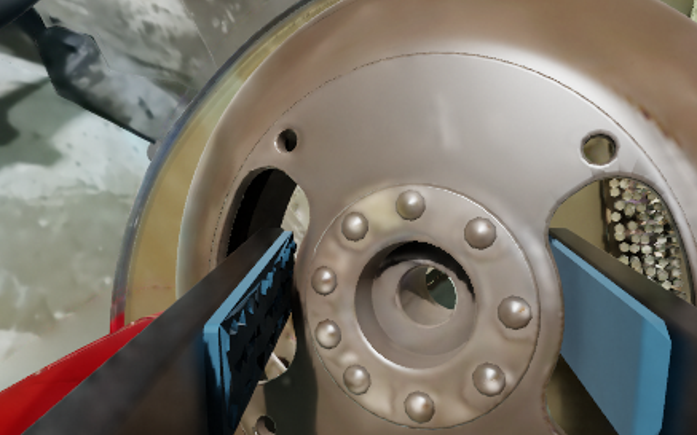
Operator: whats closer to the camera the spot at (297,386) or the spot at (173,225)
Robot: spot at (297,386)
Operator: What is the depth value of the spot at (496,187) (inches)? Round it. Leave out the unit.
Robot: 4
Operator: What's the z-distance of the spot at (334,90) from the camera (inches)? Round it. Leave out the unit.
Robot: 4
Operator: i need the depth for the spot at (295,309)
In inches, please. Round it. Leave out the unit.
Robot: 4
